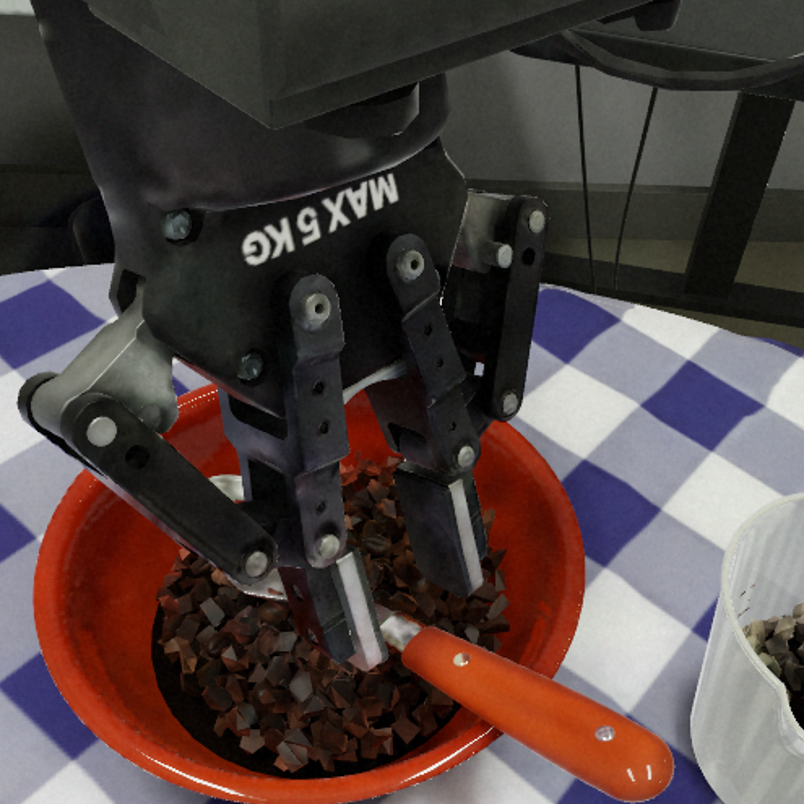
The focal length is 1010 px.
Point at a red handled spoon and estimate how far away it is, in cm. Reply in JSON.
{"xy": [510, 689], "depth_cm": 27.5}
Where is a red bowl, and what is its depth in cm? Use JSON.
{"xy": [98, 673], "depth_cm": 29.1}
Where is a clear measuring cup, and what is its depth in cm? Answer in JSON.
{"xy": [778, 795], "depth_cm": 30.1}
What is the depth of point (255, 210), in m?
0.202
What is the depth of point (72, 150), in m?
1.573
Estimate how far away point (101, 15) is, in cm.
12.3
